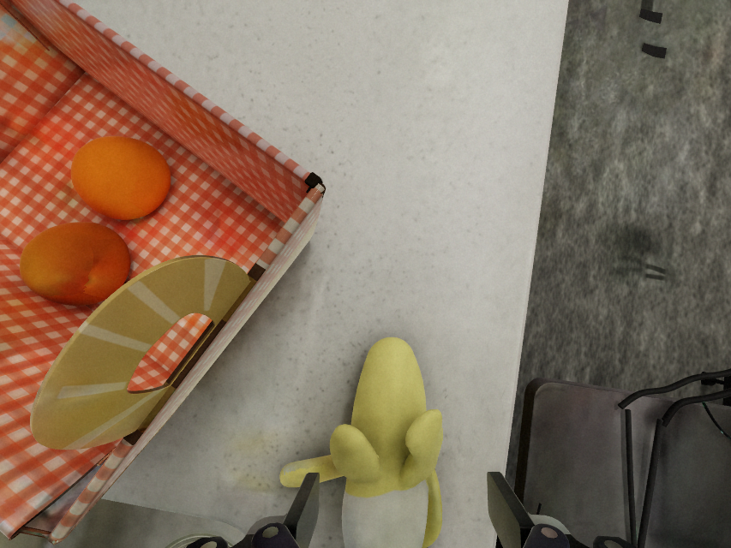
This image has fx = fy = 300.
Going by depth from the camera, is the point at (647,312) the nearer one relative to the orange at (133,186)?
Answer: nope
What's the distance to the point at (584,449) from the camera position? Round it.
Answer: 25 cm
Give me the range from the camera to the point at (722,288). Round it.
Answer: 101 cm
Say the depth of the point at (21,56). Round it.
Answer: 22 cm
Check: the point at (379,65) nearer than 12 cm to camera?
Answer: nope
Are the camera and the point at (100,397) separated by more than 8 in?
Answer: nope
